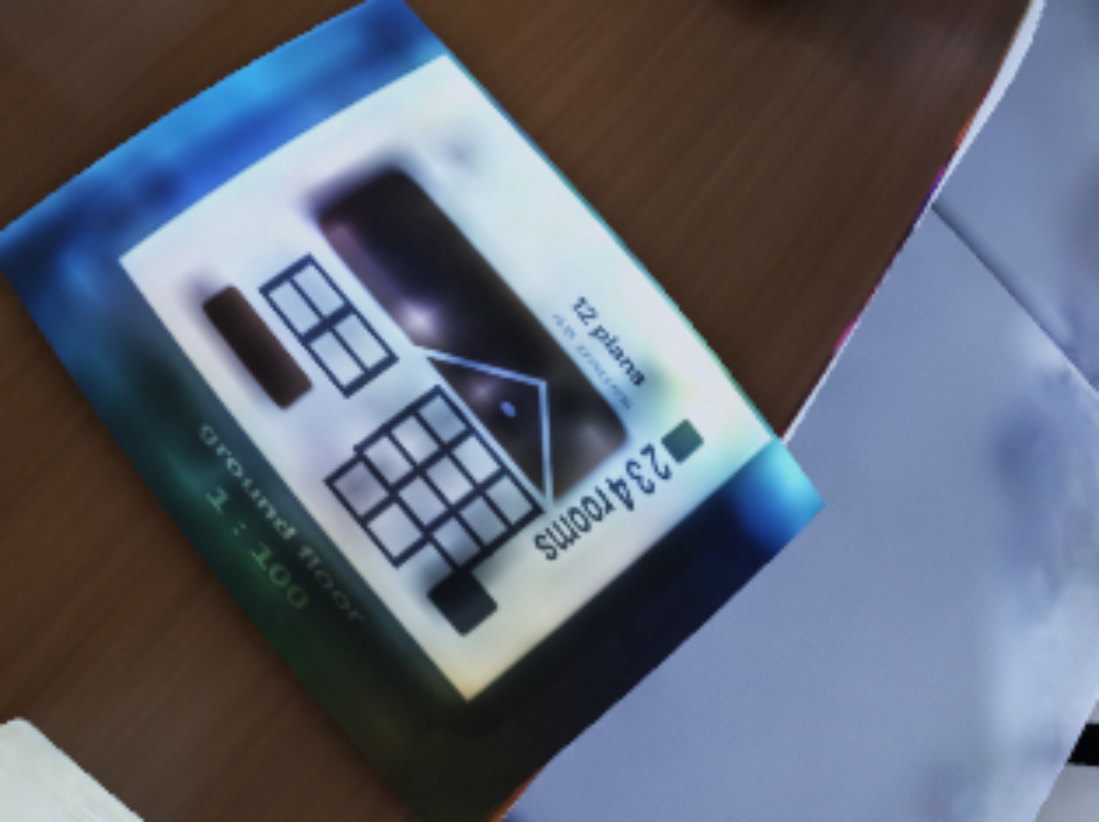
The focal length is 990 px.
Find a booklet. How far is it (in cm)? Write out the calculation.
Pixel: (341, 222)
Endpoints: (178, 106), (640, 683)
Size in pixels = √((640 - 178)² + (683 - 106)²) = 739 px
True size ≈ 18.3 cm
Distance from the camera = focal length × true size / size in pixels = 990 × 18.3 / 739 = 24.5 cm
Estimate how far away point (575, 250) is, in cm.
25.0
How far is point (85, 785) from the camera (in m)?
0.190
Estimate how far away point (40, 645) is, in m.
0.207
